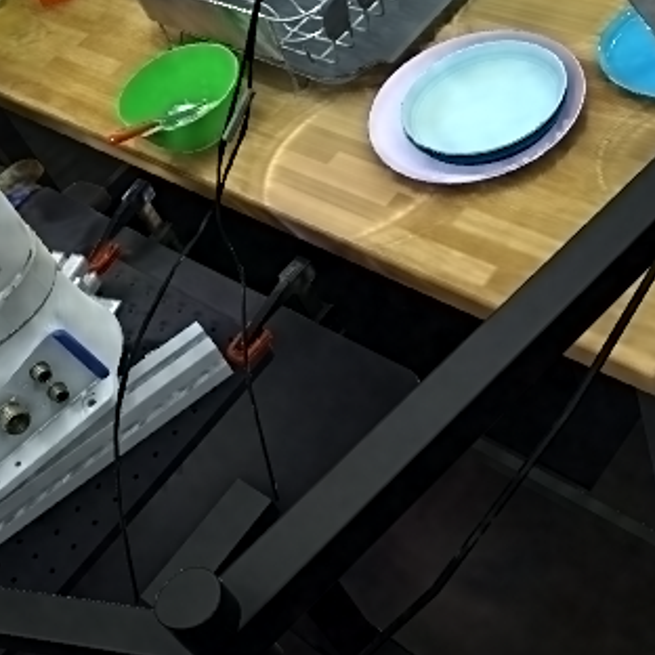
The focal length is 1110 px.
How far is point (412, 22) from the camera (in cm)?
135.8
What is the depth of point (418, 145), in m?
1.191
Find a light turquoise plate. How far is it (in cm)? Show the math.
Location: (460, 116)
Endpoints: (401, 125), (564, 71)
Size in the image = sqrt((564 - 401)**2 + (125 - 71)**2) = 172 px
Physical size ~ 18.7 cm
Depth = focal length * physical size / size in the image = 1110 * 18.7 / 172 = 120.7 cm
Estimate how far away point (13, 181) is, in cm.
175.4
